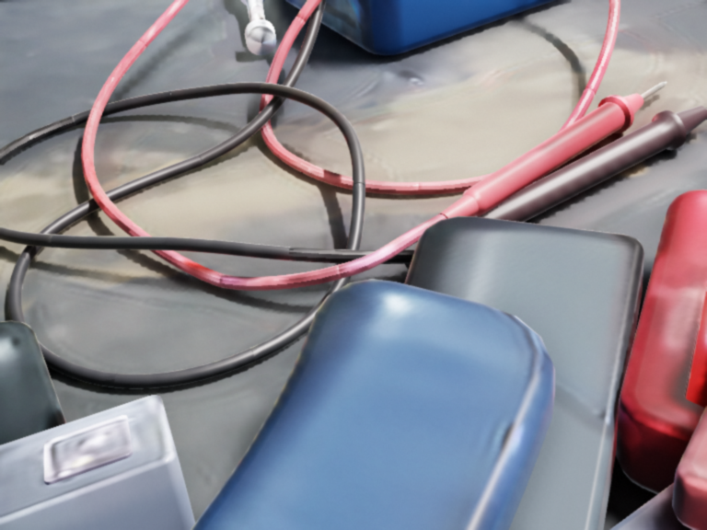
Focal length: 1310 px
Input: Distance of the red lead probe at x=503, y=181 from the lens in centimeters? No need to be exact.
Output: Approximately 37 centimeters
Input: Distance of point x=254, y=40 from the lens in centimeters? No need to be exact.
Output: Approximately 48 centimeters
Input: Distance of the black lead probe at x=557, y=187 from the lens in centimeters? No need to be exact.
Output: Approximately 38 centimeters
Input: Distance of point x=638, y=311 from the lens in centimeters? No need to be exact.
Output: Approximately 34 centimeters
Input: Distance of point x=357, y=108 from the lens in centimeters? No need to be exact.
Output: Approximately 45 centimeters
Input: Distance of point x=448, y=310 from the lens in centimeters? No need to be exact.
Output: Approximately 30 centimeters
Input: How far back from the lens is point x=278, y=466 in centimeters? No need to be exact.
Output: Approximately 26 centimeters
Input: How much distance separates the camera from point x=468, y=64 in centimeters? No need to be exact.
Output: Approximately 46 centimeters
